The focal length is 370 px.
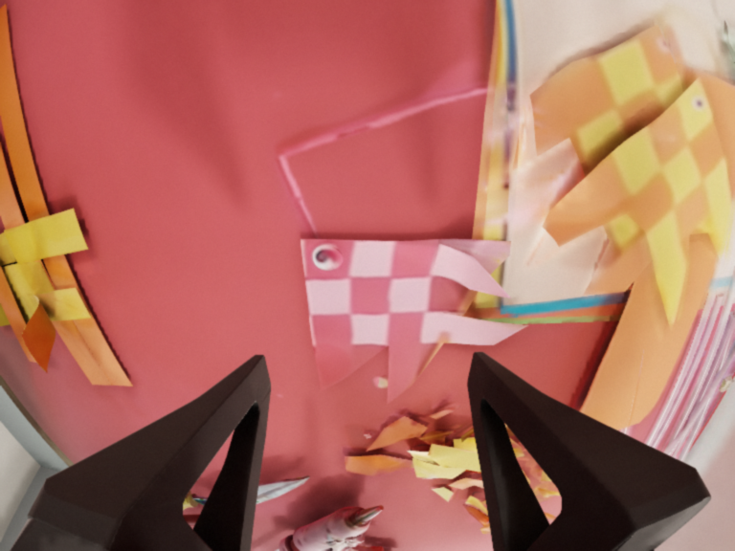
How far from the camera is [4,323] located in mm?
159

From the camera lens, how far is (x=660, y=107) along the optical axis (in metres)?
0.101

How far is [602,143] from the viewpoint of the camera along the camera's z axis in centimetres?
11.1

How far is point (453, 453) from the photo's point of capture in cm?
18.2

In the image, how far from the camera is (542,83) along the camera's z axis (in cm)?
10.5

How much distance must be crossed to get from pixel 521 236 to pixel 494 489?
0.089 m

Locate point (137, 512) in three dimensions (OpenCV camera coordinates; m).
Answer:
(-0.034, 0.035, 0.040)

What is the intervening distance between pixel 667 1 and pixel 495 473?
178 millimetres

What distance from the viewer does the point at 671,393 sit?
0.185m

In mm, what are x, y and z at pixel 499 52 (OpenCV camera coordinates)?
(43, -73, 102)

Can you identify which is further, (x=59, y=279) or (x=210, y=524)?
(x=59, y=279)

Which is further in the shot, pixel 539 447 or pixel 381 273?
pixel 381 273

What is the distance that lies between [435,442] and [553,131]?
16.8cm

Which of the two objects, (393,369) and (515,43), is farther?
(393,369)

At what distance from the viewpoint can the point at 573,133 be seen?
0.111 metres

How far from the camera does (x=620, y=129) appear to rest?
0.353 ft

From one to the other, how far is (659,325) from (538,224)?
101 mm
